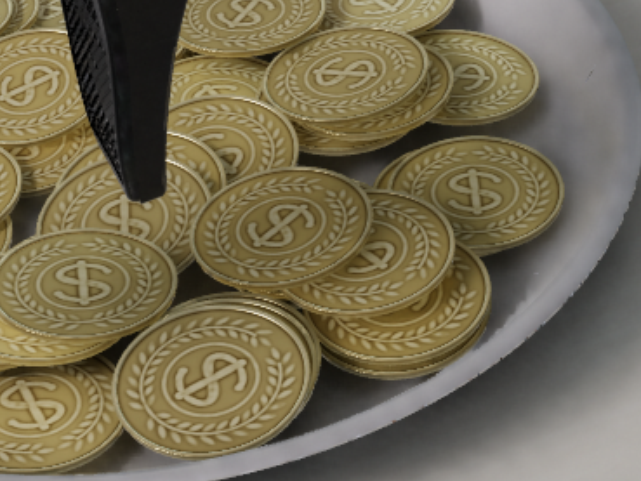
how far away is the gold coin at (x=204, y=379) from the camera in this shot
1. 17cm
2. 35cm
2

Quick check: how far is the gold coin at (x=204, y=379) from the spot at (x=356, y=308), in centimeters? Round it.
3cm

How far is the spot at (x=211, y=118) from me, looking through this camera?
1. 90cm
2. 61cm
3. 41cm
3

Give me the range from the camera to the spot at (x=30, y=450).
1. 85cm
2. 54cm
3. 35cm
3

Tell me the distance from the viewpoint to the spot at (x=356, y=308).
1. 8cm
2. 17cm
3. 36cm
3

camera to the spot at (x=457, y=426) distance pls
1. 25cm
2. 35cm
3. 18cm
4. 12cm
2

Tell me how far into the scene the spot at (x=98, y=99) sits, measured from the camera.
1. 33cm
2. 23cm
1

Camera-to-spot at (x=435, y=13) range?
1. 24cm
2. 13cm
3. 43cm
3

